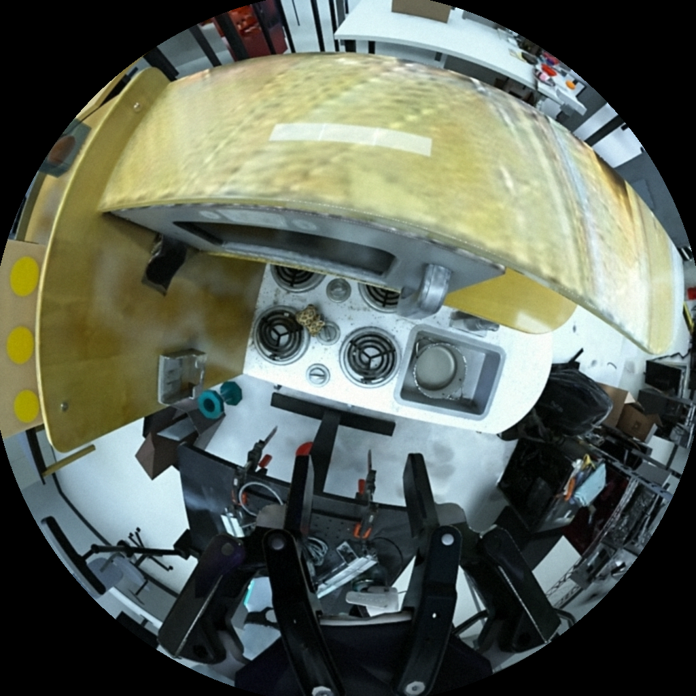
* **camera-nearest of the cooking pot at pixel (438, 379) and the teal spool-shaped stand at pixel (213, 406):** the cooking pot
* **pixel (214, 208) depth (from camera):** 12.0 cm
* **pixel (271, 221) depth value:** 13.4 cm
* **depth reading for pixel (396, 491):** 116.3 cm
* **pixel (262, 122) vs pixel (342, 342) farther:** pixel (342, 342)
